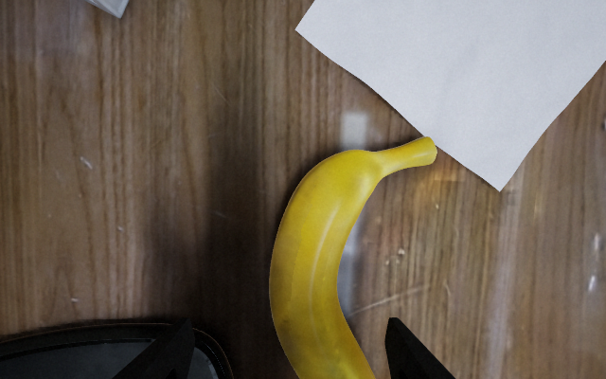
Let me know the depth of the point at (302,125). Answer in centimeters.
15.7 centimeters
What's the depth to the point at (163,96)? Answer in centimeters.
15.6 centimeters
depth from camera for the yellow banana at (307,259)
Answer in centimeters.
12.4 centimeters
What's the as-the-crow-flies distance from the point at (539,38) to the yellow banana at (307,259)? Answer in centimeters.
17.6 centimeters
